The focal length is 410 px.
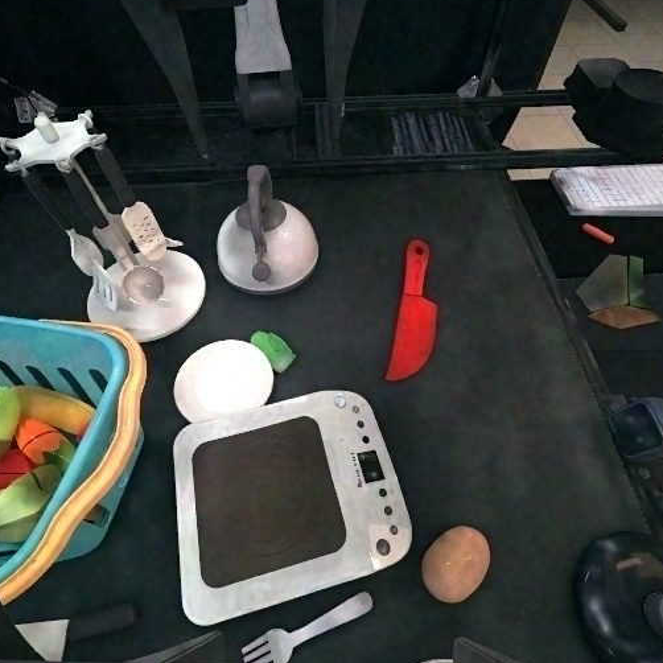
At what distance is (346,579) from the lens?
0.999 feet

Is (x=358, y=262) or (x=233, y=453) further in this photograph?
(x=358, y=262)

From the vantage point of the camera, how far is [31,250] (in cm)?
53.7

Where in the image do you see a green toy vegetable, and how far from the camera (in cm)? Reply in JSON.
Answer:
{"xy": [284, 357], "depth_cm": 43.8}

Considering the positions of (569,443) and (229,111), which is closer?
(569,443)

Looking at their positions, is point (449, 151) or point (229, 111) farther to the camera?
point (229, 111)

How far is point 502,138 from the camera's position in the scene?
0.820 metres

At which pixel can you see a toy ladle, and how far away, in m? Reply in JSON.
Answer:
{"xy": [136, 278], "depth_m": 0.429}

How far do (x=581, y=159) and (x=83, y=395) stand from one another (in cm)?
73.1

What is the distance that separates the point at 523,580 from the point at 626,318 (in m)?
0.636

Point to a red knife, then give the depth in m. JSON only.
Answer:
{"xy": [408, 354], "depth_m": 0.440}

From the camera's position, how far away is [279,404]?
1.246 ft

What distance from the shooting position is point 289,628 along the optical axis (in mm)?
316

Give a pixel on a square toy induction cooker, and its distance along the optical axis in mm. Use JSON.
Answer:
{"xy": [271, 480], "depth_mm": 343}

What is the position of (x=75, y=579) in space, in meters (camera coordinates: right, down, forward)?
(-0.208, 0.201, 0.336)

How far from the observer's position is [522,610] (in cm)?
32.0

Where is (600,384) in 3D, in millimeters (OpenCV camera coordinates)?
(279, 55, 424)

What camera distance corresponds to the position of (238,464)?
35.1cm

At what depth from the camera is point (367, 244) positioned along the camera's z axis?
535 millimetres

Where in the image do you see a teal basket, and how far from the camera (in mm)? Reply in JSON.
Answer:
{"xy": [119, 363], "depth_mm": 296}

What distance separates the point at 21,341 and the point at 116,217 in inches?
6.49

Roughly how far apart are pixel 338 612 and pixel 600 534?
0.752 feet
